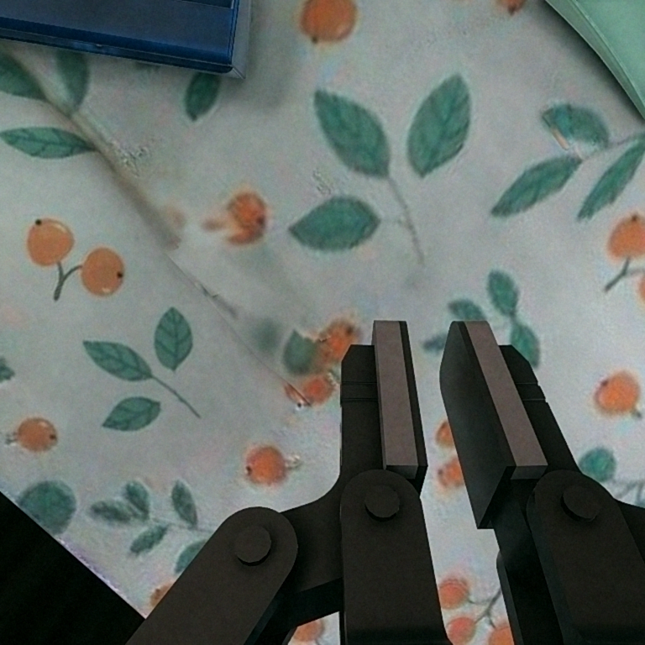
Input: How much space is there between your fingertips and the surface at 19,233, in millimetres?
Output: about 225 millimetres
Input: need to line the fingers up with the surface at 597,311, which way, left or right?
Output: right
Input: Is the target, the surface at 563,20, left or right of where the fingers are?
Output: right
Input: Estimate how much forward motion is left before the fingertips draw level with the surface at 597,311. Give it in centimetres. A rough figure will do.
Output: about 12 centimetres
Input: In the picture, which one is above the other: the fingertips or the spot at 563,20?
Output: the spot at 563,20
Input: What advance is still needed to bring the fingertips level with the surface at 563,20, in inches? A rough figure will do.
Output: about 7 inches
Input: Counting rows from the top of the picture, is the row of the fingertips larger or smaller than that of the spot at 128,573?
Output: smaller
